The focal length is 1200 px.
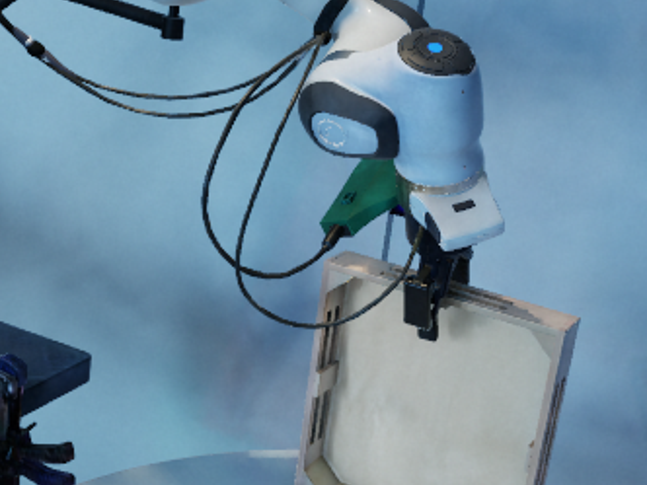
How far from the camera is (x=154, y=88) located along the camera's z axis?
7.492ft

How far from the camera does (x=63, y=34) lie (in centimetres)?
234.8

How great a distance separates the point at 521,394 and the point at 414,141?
13.74 inches

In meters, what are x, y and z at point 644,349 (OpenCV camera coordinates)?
(0.524, 0.176, 1.983)

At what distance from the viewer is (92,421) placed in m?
2.55

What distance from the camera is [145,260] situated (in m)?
2.39

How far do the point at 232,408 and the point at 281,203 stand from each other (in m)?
0.44

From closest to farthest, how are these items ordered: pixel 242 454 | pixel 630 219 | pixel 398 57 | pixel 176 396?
pixel 398 57 < pixel 242 454 < pixel 630 219 < pixel 176 396

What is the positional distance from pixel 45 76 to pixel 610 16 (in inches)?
44.10

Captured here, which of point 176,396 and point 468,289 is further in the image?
point 176,396

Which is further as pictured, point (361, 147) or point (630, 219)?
point (630, 219)

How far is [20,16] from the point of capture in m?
2.38

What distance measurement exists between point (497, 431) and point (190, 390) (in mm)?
1171

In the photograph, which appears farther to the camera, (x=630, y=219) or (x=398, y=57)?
(x=630, y=219)

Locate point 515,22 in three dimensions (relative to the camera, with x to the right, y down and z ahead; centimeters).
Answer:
(30.8, -35.3, 195.1)

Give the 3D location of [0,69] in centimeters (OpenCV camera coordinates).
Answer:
(-65.8, -35.4, 243.7)

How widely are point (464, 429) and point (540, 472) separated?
10.5cm

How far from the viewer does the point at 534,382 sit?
1.31 metres

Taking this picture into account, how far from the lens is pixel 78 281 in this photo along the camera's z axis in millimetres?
2477

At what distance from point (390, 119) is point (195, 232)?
124.0 cm

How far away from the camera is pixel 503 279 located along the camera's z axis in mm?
2062

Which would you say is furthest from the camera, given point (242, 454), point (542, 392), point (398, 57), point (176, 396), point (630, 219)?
point (176, 396)

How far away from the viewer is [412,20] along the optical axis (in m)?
1.21
